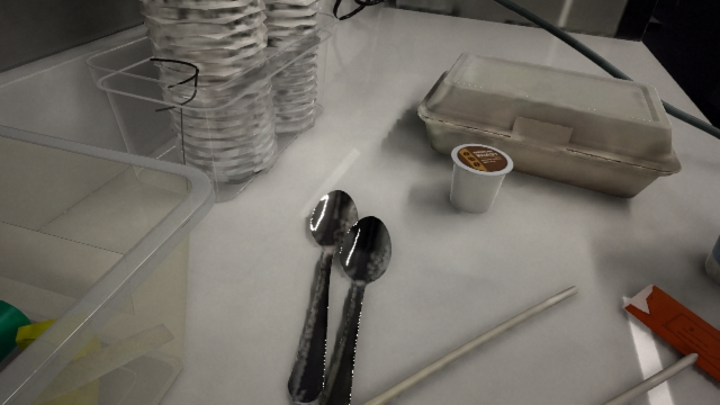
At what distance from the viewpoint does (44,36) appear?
0.305 m

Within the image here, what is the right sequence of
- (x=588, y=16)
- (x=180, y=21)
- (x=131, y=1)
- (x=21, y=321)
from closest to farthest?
(x=21, y=321)
(x=180, y=21)
(x=131, y=1)
(x=588, y=16)

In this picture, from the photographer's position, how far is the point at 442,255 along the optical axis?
1.067ft

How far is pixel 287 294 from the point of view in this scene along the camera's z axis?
285mm

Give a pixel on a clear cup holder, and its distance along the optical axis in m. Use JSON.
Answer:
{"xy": [213, 144], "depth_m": 0.324}

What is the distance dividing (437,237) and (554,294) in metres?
0.092

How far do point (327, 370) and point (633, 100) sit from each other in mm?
375

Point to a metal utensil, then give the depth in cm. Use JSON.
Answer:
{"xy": [359, 248], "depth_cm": 31.8}

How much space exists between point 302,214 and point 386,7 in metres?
0.769

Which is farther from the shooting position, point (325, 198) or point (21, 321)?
point (325, 198)

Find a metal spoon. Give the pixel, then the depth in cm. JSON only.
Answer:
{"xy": [340, 207], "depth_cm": 34.8}

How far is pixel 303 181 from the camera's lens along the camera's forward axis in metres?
0.392

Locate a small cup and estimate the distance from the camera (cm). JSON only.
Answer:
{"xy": [470, 196], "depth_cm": 35.8}

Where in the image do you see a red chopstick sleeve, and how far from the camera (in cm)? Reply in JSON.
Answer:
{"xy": [662, 316], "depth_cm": 28.1}

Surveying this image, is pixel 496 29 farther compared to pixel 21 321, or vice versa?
pixel 496 29

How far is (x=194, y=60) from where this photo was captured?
1.021 ft

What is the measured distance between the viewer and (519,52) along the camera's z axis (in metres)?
0.761

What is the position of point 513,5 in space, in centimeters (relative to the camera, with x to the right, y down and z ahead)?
(17.4, -22.4, 49.3)

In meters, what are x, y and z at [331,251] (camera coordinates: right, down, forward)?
(-0.021, 0.035, 0.313)

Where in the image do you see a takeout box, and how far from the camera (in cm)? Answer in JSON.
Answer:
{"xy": [513, 105], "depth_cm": 39.3}

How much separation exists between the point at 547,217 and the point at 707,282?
0.388 feet

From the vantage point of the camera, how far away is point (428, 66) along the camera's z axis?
0.667m

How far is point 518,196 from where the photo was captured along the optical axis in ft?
1.301
